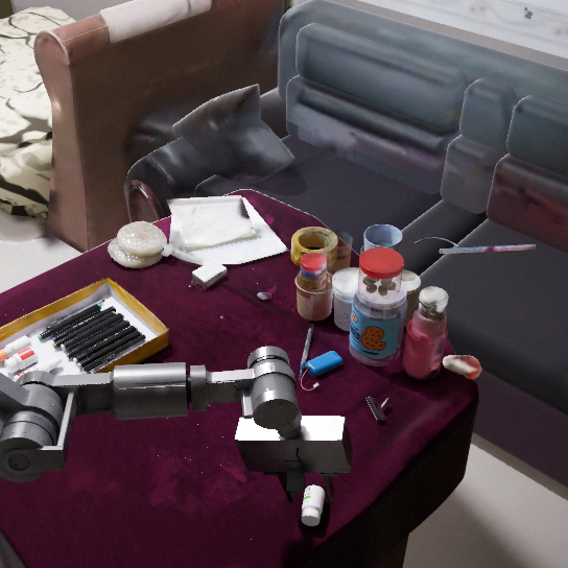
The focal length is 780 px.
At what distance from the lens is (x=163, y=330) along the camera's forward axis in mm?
1617

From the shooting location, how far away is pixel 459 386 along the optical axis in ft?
5.018

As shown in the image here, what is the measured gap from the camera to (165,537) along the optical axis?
1273mm

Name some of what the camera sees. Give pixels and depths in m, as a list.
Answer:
- pink bottle (429, 329): 1.473 m
- white papers (267, 245): 1.890 m
- white pill bottle (315, 501): 1.290 m

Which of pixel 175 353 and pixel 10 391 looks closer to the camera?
pixel 10 391

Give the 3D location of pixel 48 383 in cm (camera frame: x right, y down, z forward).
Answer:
(-30.1, 12.7, 99.5)

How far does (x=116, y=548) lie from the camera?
4.119 ft

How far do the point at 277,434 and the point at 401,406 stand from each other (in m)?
0.410

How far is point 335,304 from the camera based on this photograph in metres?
1.640

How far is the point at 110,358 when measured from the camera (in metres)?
1.585

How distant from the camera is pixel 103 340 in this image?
1610 mm

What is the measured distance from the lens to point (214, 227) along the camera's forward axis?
1.928 meters

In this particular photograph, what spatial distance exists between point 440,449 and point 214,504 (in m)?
0.441

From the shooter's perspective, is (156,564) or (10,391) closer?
(10,391)

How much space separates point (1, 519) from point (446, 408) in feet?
2.664

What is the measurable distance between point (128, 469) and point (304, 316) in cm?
51.4

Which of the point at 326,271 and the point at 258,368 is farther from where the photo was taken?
the point at 326,271

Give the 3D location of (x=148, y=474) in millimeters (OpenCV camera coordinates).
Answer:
(-238, 335, 1369)
